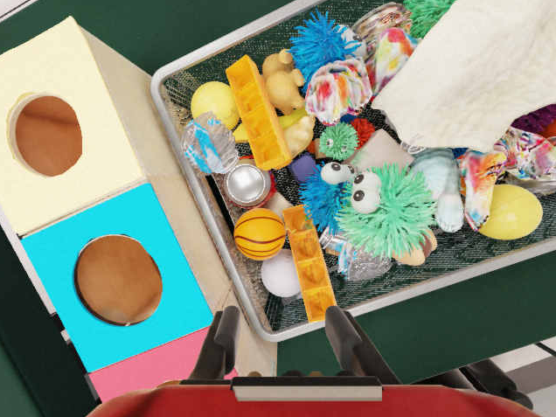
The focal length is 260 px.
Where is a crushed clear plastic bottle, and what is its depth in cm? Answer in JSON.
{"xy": [206, 140], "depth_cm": 26.8}
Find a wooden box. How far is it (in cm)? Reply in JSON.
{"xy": [104, 300], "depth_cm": 26.6}
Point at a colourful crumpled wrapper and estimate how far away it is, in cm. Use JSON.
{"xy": [349, 85], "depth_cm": 24.2}
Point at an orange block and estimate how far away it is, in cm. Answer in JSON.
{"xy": [264, 144], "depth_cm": 28.5}
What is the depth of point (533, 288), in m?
0.34
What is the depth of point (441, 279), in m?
0.27
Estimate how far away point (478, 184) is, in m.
0.25
